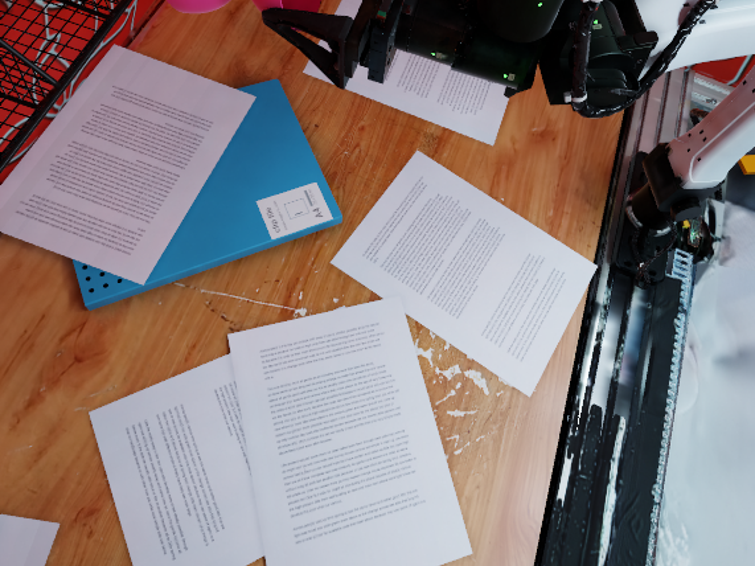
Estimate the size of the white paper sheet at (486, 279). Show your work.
Actual span ≈ 29.7 cm
Opposite edges: (374, 205), (563, 331)
Span in the image = √((563 − 374)² + (331 − 205)²) = 227 px
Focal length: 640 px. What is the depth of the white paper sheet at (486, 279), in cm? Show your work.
Depth = focal length × actual span / span in the image = 640 × 29.7 / 227 = 83.7 cm
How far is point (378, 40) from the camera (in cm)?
46.2
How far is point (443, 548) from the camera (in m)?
0.69
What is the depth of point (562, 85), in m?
0.49
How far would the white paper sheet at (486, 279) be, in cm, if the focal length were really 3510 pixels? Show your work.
Depth = focal length × actual span / span in the image = 3510 × 29.7 / 227 = 459.2 cm
